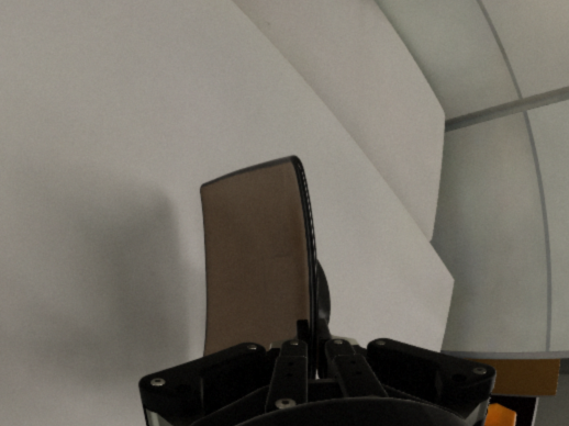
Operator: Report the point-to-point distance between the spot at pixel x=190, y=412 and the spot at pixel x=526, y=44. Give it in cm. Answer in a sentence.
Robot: The estimated distance from the spot at pixel x=526, y=44 to the spot at pixel x=190, y=412 is 128.9 cm.
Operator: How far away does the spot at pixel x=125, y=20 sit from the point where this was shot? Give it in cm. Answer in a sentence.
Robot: From where the picture was taken, the spot at pixel x=125, y=20 is about 34.0 cm away.
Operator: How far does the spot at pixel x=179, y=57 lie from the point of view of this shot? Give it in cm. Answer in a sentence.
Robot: From the look of it, the spot at pixel x=179, y=57 is 39.2 cm from the camera.
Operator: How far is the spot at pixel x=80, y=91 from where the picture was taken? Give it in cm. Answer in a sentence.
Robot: The camera is separated from the spot at pixel x=80, y=91 by 30.1 cm.
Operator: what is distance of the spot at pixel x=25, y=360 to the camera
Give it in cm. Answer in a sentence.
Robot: From the viewpoint of this photo, the spot at pixel x=25, y=360 is 22.9 cm away.
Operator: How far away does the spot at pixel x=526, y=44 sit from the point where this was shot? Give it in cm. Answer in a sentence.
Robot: The spot at pixel x=526, y=44 is at a depth of 79.4 cm.
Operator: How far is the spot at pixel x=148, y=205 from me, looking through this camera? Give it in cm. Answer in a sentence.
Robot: From the viewpoint of this photo, the spot at pixel x=148, y=205 is 34.8 cm away.
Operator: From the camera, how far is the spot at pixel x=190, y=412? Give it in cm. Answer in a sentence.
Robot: The spot at pixel x=190, y=412 has a depth from the camera of 8.8 cm.
